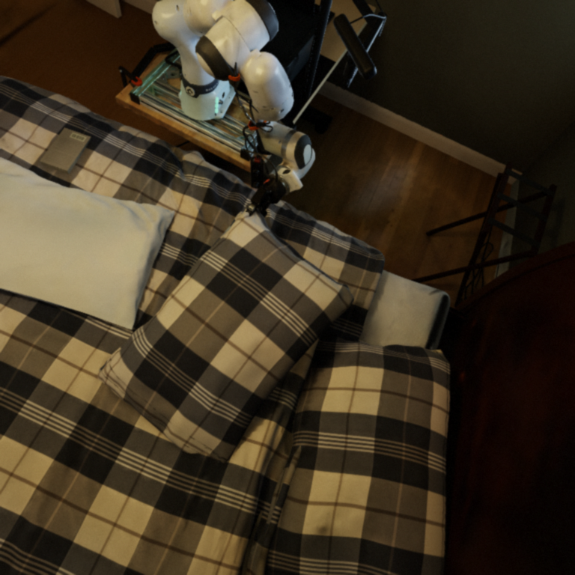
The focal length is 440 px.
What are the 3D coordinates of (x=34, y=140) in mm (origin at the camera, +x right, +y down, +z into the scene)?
(-921, -535, 1595)

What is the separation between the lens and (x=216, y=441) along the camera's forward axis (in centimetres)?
120.0

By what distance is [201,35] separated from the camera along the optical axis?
1193 mm

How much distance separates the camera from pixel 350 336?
4.821 ft

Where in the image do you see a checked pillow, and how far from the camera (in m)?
[214,339], 1.167 m

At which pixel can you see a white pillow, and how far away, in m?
(81, 271), 1.344 m

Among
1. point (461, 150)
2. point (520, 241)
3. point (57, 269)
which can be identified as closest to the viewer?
point (57, 269)

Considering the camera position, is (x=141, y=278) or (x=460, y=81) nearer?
(x=141, y=278)

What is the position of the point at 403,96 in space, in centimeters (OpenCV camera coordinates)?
(67.8, -112.2, 257.2)

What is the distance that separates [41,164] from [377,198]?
5.567ft

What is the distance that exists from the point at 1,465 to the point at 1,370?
261 mm

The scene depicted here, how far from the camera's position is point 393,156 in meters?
2.676

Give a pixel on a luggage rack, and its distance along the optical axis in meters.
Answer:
[544, 217], 1.796 meters

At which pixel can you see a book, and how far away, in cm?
(63, 147), 158.8 cm

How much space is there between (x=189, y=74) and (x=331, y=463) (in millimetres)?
1279

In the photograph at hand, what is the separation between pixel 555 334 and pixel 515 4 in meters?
1.597

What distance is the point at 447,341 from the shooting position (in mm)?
1867

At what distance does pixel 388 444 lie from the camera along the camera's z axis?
1.205 meters

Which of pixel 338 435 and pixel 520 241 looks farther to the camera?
pixel 520 241

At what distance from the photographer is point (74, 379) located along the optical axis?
128.1 centimetres

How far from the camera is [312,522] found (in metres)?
1.147
